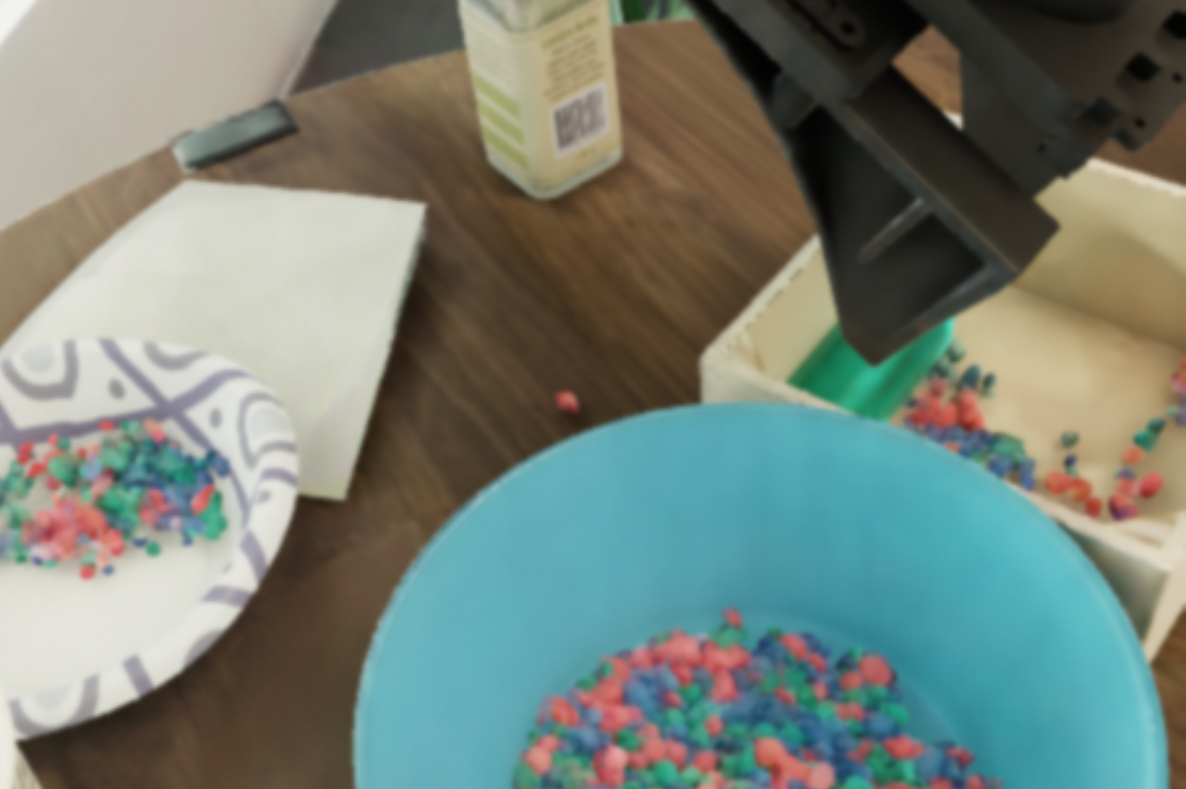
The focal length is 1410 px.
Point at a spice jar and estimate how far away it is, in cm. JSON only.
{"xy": [538, 58], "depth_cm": 49.4}
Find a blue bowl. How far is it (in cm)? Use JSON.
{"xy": [955, 623], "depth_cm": 35.9}
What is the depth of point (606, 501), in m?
0.377
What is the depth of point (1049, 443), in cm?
42.5
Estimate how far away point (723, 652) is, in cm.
38.6
